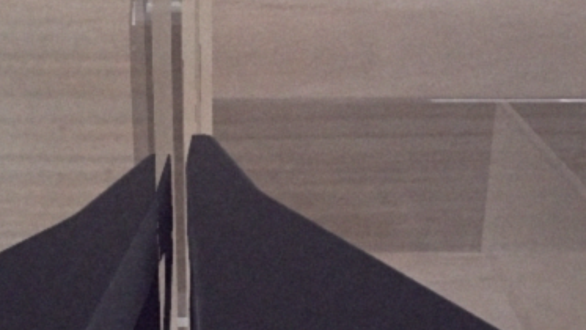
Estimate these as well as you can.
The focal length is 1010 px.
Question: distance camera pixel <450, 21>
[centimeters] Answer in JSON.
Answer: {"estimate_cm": 27.5}

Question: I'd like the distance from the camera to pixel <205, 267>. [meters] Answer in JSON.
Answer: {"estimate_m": 0.074}

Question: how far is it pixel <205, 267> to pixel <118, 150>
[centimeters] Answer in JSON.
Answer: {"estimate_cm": 21.4}

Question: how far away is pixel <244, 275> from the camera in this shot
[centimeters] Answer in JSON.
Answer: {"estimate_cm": 7.3}

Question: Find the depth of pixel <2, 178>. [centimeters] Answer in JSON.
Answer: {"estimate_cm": 28.4}

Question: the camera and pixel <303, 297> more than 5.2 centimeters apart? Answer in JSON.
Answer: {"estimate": true}

